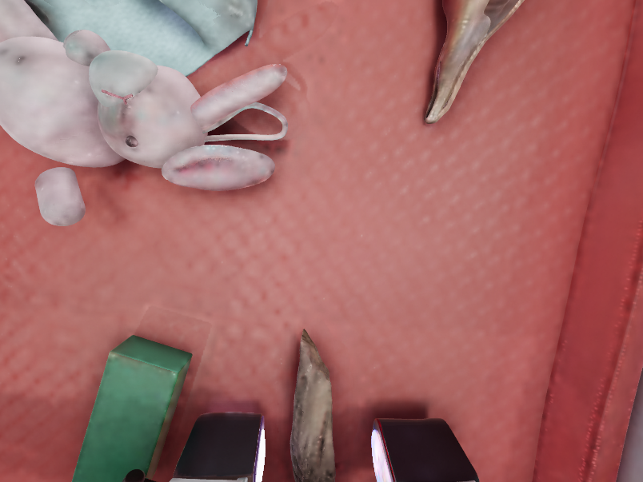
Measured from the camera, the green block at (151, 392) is 0.106 m away.
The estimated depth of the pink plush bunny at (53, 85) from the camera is 0.066 m.
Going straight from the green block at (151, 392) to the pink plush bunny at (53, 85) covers 0.112 m.
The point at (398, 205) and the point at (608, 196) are 0.088 m apart.
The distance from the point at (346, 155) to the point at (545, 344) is 0.126 m.
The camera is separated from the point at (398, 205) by 0.115 m.
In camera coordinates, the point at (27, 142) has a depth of 0.072 m.
